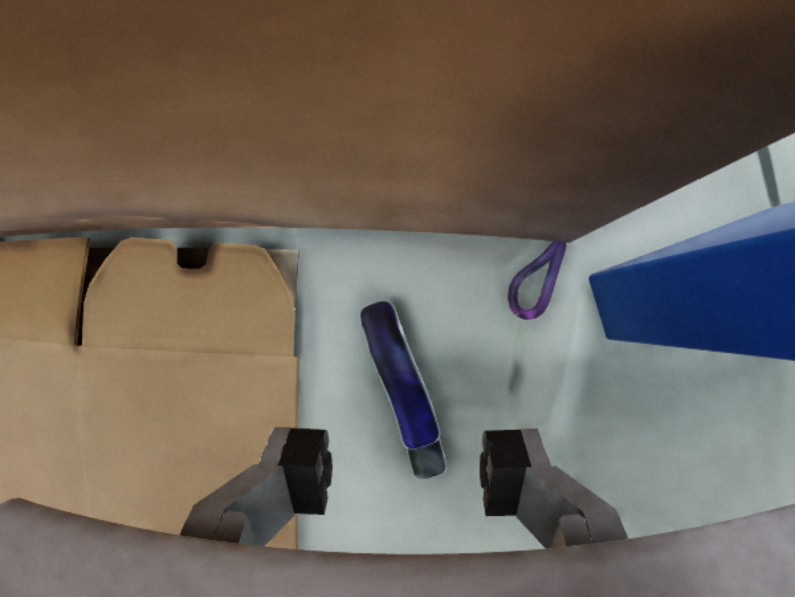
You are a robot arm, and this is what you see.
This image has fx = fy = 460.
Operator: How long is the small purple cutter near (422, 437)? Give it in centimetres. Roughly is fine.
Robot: I make the small purple cutter near (422, 437) about 9 centimetres.
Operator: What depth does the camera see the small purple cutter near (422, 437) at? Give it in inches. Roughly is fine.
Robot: Somewhere near 8 inches.
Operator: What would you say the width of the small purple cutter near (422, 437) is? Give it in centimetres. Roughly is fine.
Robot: 2 centimetres
